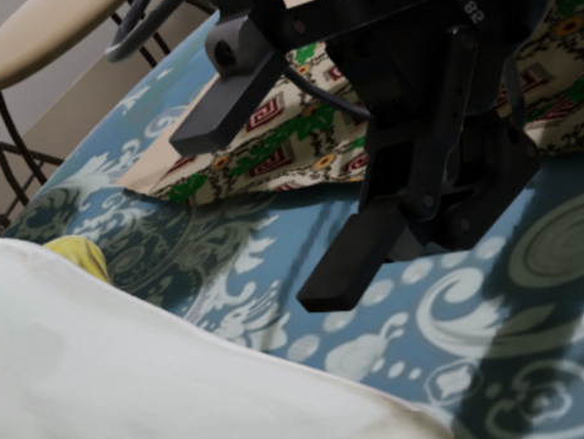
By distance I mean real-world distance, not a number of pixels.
What is the Euclidean distance between the spot at pixel [101, 290] and the spot at pixel [306, 146]?
Answer: 0.279 m
Estimate the camera's range to the stool @ [22, 34].
Answer: 1.193 m
How far is the spot at pixel [298, 342] to the stool @ [22, 34]?
Answer: 0.746 m
Find the distance between the spot at pixel [306, 146] and the camera.
Answer: 0.672 m
How far is it from the spot at pixel [568, 52] over to the spot at pixel [325, 1]?
Answer: 0.224 m
Determine whether the spot at pixel [101, 290] or the spot at pixel [298, 342] is closer to the camera.
Answer: the spot at pixel [101, 290]
